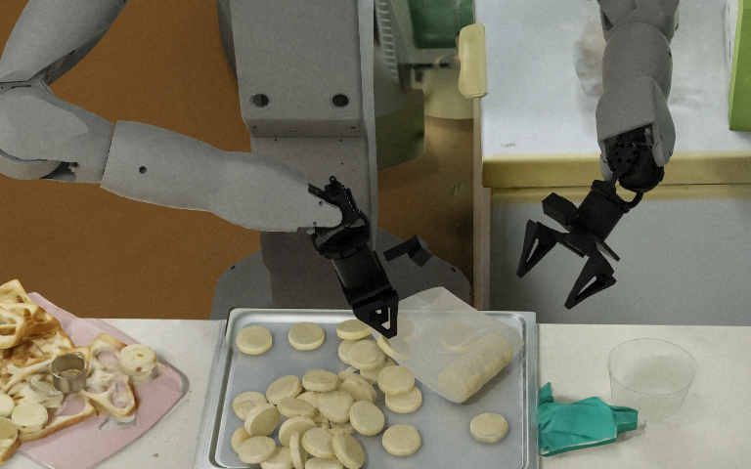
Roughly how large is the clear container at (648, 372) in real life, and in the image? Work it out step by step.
Real size ≈ 12.4 cm
Edges: (608, 355), (685, 396)
Apparent size = √((685 − 608)² + (396 − 355)²) = 87 px
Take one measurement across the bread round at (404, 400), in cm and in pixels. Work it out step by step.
Real size ≈ 5.2 cm
Edges: (387, 406), (421, 395)
Apparent size = √((421 − 387)² + (406 − 395)²) = 36 px
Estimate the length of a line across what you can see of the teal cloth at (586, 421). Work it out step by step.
Real size ≈ 14.3 cm
Edges: (535, 418), (637, 424)
Apparent size = √((637 − 535)² + (424 − 418)²) = 102 px
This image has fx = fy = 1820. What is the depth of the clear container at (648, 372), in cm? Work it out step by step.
Depth = focal length × real size ÷ apparent size = 1820 × 12.4 ÷ 87 = 259.4 cm
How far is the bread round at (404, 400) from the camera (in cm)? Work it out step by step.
Depth = focal length × real size ÷ apparent size = 1820 × 5.2 ÷ 36 = 262.9 cm
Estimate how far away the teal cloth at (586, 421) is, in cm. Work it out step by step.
Depth = focal length × real size ÷ apparent size = 1820 × 14.3 ÷ 102 = 255.2 cm
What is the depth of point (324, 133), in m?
2.802
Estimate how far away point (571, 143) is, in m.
3.057
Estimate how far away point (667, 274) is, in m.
3.184
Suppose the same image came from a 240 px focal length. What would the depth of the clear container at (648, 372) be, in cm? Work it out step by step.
Depth = focal length × real size ÷ apparent size = 240 × 12.4 ÷ 87 = 34.2 cm
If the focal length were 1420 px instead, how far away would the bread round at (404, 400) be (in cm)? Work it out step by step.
Depth = focal length × real size ÷ apparent size = 1420 × 5.2 ÷ 36 = 205.1 cm
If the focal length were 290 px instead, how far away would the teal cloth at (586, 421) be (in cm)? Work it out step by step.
Depth = focal length × real size ÷ apparent size = 290 × 14.3 ÷ 102 = 40.7 cm
